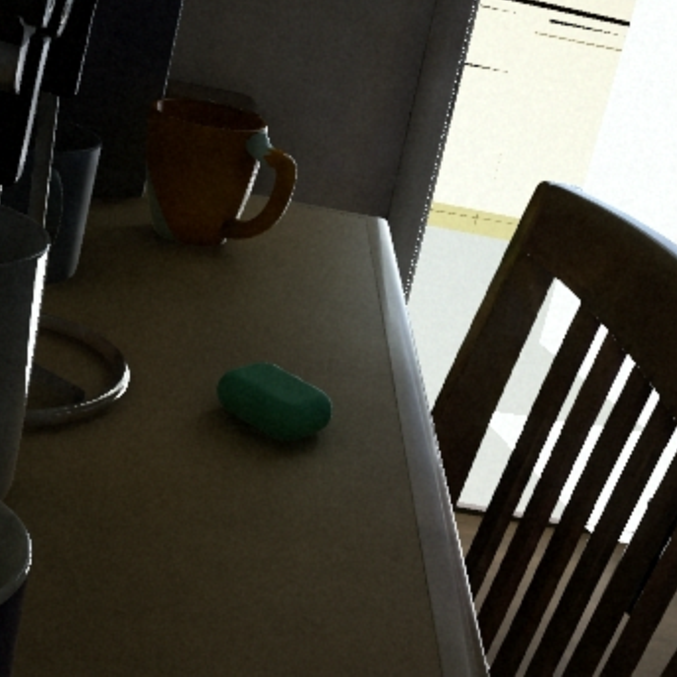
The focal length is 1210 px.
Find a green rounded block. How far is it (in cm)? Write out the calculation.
Position in the image: (252, 396)
Endpoints: (225, 374), (323, 428)
Size in pixels = sqrt((323 - 225)^2 + (428 - 374)^2) = 112 px
Actual size ≈ 6.0 cm
Depth = focal length * actual size / size in pixels = 1210 * 6.0 / 112 = 64.8 cm
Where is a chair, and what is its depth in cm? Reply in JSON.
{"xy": [652, 319], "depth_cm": 72.4}
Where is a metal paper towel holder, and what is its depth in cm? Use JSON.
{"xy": [69, 412], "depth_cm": 60.0}
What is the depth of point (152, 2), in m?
0.894
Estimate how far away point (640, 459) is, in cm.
69.2
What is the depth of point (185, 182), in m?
0.857
